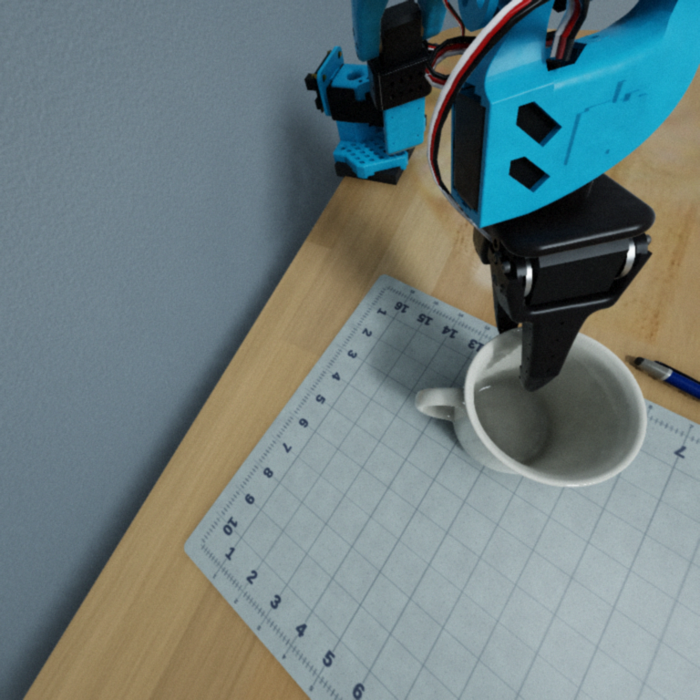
Operator: From this vantage point, how far off is the white mug at pixel (x=583, y=423)?
Robot: approximately 7.2 inches
Operator: Tell me which of the pen at pixel (x=684, y=380) and point (x=111, y=273) is more distant from the lens.
Robot: point (x=111, y=273)
Operator: Please tell me the depth of point (x=587, y=674) as seen from the camera.
Robot: approximately 7.3 inches
Operator: If I'm looking through this camera, how far away is point (x=470, y=485)?
Robot: approximately 9.1 inches
Operator: For this image, determine the depth of point (x=328, y=52).
Robot: approximately 12.6 inches
Operator: From this vantage point, how far off is point (x=469, y=644)?
Robot: approximately 7.9 inches
Operator: how far away is point (x=69, y=475) from the camera in this shot
Robot: approximately 15.3 inches
Operator: how far is it the white mug at pixel (x=583, y=423) to point (x=111, y=273)
Robot: approximately 17.5 inches
